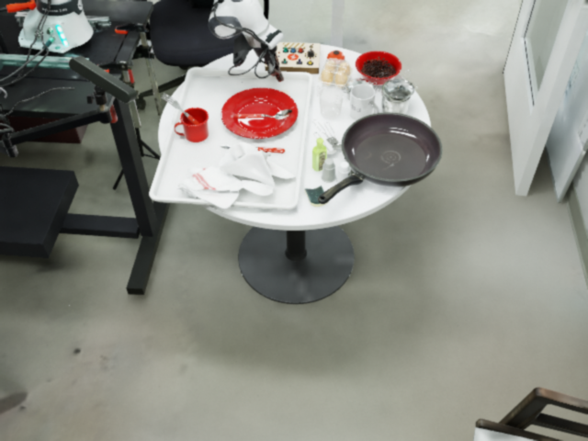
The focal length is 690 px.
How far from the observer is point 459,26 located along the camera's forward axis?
3.95 metres

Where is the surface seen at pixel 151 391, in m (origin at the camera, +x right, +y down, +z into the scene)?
(-0.511, 0.613, 2.485)

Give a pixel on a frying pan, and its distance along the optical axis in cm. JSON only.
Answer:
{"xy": [406, 157], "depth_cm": 220.4}

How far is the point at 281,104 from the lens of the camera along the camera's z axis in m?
2.37

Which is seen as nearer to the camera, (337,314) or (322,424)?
(322,424)

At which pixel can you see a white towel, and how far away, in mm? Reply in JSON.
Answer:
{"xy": [242, 152], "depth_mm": 2107}

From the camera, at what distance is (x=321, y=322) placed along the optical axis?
2.67 metres

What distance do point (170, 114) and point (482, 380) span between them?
1.45m

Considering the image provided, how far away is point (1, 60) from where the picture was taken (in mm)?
2106

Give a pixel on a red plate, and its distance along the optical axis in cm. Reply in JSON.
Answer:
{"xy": [267, 97], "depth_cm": 238.7}

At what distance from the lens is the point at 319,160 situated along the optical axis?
2.13m

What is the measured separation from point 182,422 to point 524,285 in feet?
4.68

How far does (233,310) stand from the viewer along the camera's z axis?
270.7cm

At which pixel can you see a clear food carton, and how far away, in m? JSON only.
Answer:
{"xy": [339, 70], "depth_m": 2.398}

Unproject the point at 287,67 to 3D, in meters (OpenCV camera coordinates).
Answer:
(-0.025, -0.547, 2.481)

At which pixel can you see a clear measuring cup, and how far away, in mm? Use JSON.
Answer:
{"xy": [325, 96], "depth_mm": 2334}

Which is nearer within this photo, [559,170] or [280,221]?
[280,221]

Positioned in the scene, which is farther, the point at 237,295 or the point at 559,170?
the point at 559,170

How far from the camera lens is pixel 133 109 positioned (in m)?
2.21

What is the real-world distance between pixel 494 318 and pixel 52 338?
66.54 inches

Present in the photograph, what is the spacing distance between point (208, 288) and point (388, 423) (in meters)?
0.88

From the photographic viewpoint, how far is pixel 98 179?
3.18 meters
